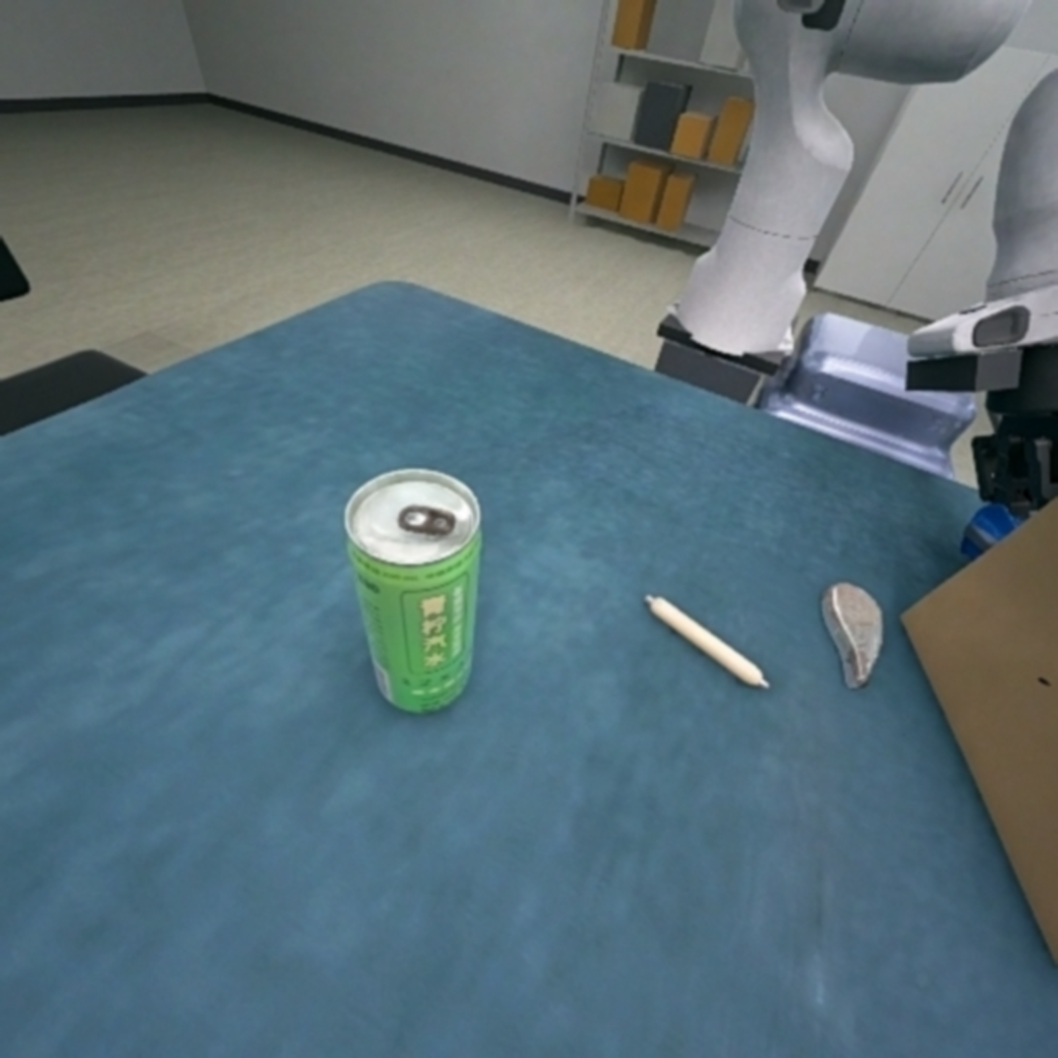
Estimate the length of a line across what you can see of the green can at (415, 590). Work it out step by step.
Actual size: about 5.2 cm
Edges: (358, 590), (477, 590)
Apparent size = 477 - 358 = 119 px
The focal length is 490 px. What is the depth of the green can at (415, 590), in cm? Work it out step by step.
Distance = focal length * actual size / apparent size = 490 * 5.2 / 119 = 21.4 cm
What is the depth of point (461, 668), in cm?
27.0
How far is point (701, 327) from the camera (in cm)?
66.1
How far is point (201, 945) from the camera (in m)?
0.211
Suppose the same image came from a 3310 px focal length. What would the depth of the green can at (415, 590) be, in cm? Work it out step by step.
Distance = focal length * actual size / apparent size = 3310 * 5.2 / 119 = 144.6 cm
